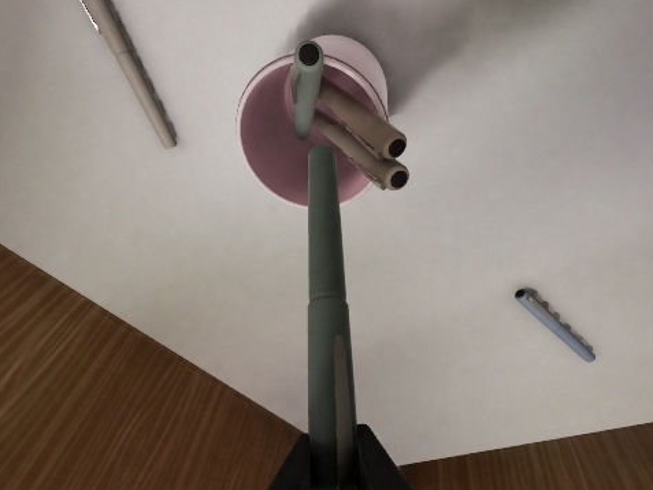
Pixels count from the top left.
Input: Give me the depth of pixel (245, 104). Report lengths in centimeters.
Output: 20.6 cm
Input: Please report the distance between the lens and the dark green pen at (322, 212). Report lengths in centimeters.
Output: 13.7 cm
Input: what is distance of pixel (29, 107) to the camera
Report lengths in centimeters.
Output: 33.0 cm
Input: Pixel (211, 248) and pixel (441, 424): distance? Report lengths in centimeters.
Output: 45.7 cm
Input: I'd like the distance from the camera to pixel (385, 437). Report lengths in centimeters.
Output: 61.2 cm
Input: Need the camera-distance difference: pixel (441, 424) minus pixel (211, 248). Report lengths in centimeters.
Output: 15.5 cm
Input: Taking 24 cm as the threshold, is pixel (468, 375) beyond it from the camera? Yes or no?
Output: Yes
